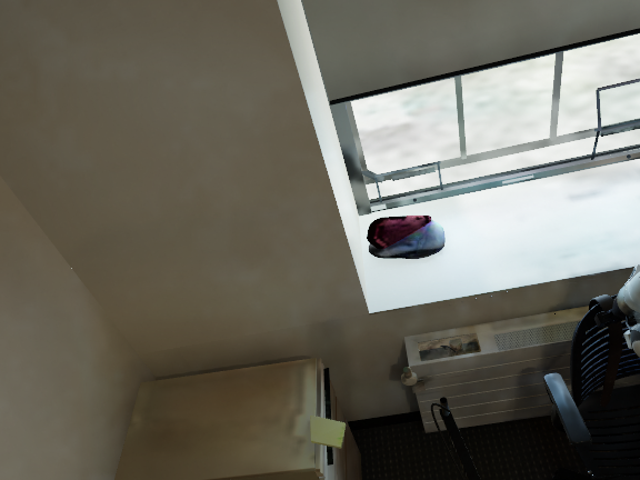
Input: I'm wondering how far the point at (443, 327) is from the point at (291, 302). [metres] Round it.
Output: 0.5 m
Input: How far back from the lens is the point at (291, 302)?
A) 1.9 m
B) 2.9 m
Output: A) 1.9 m
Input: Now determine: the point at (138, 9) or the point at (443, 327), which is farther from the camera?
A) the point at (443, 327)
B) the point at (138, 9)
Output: A) the point at (443, 327)
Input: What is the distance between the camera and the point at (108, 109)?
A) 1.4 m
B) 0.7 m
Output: A) 1.4 m
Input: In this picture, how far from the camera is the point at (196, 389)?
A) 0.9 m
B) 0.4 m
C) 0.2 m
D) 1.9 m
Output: D) 1.9 m
